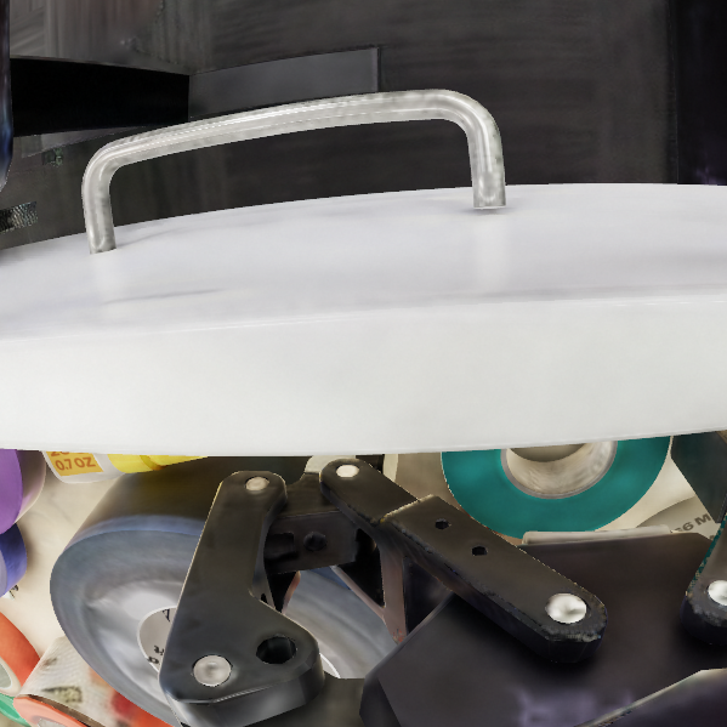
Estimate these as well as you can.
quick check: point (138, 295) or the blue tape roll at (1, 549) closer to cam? point (138, 295)
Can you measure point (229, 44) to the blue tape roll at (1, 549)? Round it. 82 centimetres
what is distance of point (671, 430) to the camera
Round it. 6 centimetres
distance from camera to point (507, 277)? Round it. 6 centimetres
